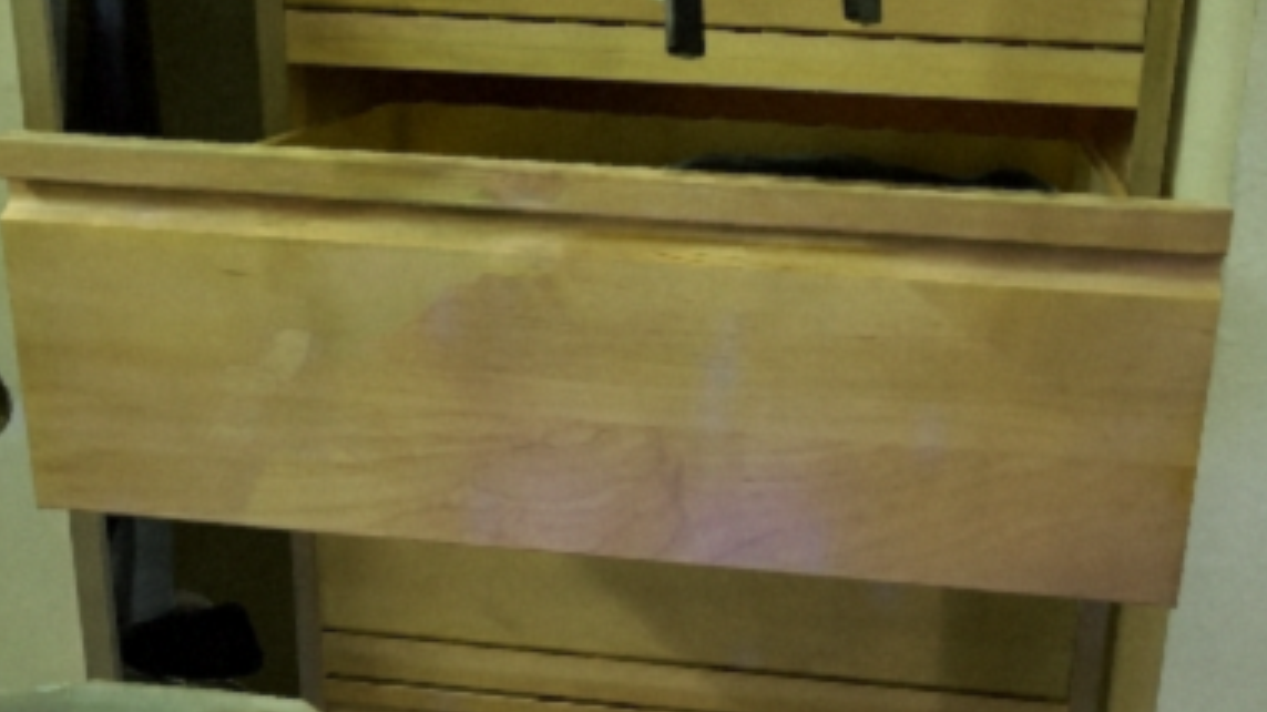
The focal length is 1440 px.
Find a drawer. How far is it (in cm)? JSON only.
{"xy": [862, 347], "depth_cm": 69.8}
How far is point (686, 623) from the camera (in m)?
1.14
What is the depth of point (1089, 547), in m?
0.72
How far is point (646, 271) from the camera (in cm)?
69.9
